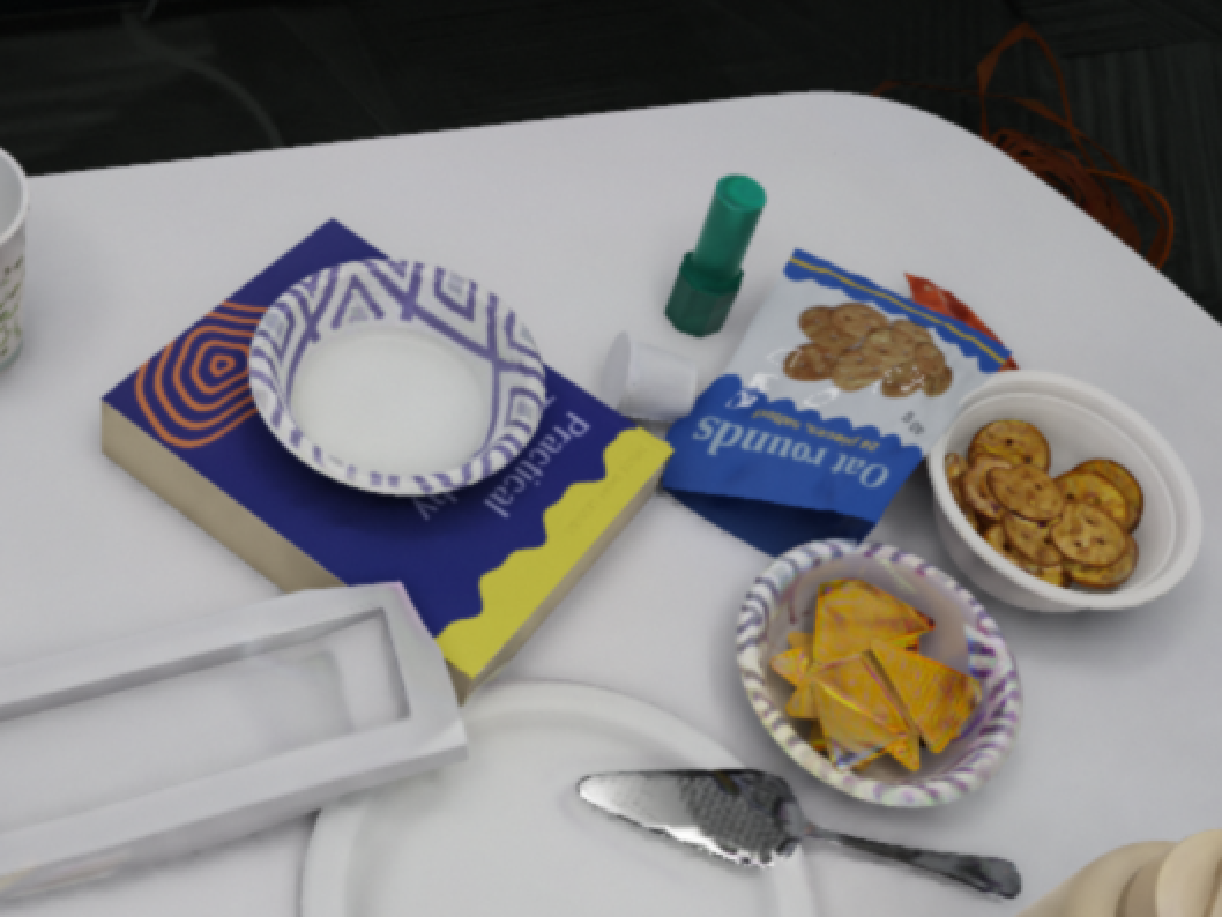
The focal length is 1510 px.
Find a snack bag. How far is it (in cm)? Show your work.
Pixel: (807, 442)
Endpoints: (738, 537), (905, 298)
Span in the image = sqrt((905 - 738)**2 + (537 - 298)**2) = 292 px
True span ~ 17.5 cm
Distance = focal length * true span / span in the image = 1510 * 17.5 / 292 = 90.5 cm
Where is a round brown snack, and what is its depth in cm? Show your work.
Pixel: (1010, 430)
Endpoints: (971, 441), (1050, 448)
Span in the image = sqrt((1050 - 971)**2 + (448 - 441)**2) = 79 px
True span ~ 4.9 cm
Distance = focal length * true span / span in the image = 1510 * 4.9 / 79 = 93.7 cm
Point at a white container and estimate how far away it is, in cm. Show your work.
Pixel: (206, 707)
Endpoints: (172, 624), (226, 840)
Span in the image = sqrt((226 - 172)**2 + (840 - 624)**2) = 223 px
True span ~ 10.4 cm
Distance = focal length * true span / span in the image = 1510 * 10.4 / 223 = 70.4 cm
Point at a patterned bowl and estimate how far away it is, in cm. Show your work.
Pixel: (433, 414)
Endpoints: (250, 376), (545, 376)
Span in the image = 545 - 250 = 295 px
True span ~ 15.1 cm
Distance = focal length * true span / span in the image = 1510 * 15.1 / 295 = 77.3 cm
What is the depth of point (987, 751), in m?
0.748
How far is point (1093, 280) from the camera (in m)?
1.002
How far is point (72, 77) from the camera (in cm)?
199.4
